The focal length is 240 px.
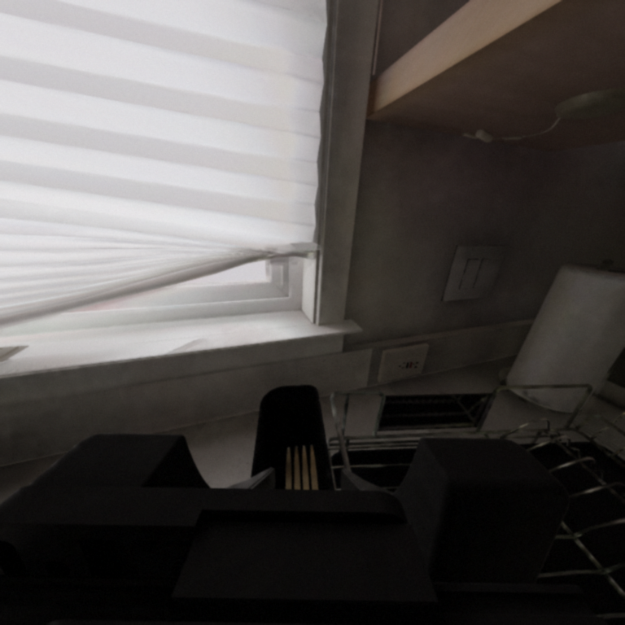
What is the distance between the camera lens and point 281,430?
0.280 meters

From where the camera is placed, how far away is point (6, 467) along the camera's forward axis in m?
0.353

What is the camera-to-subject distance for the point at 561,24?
16.0 cm

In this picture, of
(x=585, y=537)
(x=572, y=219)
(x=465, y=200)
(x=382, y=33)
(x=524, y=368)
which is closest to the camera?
(x=585, y=537)

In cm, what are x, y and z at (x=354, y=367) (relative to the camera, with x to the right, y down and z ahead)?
(9.0, 11.7, 51.1)

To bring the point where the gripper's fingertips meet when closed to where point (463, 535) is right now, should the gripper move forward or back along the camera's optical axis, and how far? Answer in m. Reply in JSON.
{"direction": "back", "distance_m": 0.098}

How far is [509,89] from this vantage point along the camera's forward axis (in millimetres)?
246

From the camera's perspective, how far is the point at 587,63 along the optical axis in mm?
199

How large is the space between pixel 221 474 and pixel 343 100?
550 millimetres

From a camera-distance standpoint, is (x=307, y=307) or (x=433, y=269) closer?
(x=307, y=307)

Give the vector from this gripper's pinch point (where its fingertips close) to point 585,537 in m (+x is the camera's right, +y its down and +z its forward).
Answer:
(0.308, 0.157, 0.128)

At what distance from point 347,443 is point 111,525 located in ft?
1.099

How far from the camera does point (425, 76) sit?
0.787ft

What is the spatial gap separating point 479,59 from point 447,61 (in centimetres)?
2.8

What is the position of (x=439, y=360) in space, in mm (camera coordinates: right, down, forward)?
(315, 118, 594)

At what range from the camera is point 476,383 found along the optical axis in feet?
1.879

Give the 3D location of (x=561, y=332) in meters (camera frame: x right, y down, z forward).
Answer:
(0.481, 0.038, 0.460)

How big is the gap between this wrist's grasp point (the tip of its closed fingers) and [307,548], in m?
0.127

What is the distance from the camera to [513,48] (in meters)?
0.186

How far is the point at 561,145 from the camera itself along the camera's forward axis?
1.411ft

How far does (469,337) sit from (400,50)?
22.40 inches

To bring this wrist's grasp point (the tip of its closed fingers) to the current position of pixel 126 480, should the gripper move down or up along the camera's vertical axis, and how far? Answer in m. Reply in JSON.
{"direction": "up", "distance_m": 0.068}

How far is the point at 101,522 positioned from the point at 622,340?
0.697m

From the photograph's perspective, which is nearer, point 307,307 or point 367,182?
point 367,182

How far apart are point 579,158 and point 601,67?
1.507ft

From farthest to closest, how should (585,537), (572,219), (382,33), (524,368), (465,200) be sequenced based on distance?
1. (572,219)
2. (524,368)
3. (465,200)
4. (382,33)
5. (585,537)

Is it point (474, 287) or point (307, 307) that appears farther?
point (474, 287)
